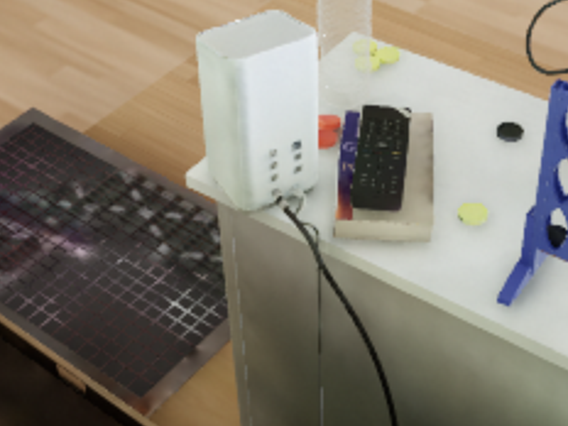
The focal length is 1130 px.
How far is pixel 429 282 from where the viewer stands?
3.873 feet

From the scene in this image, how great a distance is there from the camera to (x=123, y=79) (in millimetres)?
2515

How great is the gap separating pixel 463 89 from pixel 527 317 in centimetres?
38.1

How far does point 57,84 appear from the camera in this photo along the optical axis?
251.3 centimetres

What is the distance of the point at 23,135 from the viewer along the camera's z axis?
93.76 inches

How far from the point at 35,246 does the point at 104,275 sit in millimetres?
163

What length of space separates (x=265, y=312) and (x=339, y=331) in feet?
0.38

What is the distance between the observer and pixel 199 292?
6.663 feet

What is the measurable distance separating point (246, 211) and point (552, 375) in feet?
1.21

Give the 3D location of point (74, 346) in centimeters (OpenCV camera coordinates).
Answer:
(-36.1, 22.9, 195.2)

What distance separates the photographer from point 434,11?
2.66 meters

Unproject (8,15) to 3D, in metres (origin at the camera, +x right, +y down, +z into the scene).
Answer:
(-0.673, -0.481, 2.730)

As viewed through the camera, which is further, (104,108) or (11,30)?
(11,30)

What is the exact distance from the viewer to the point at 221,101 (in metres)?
1.18

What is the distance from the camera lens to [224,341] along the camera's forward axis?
194.1 centimetres

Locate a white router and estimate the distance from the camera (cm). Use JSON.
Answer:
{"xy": [258, 135], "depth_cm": 118.8}

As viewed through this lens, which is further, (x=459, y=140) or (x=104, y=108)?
(x=104, y=108)

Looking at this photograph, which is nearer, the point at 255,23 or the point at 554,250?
the point at 554,250

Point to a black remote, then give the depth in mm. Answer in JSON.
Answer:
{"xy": [375, 155], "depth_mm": 1250}
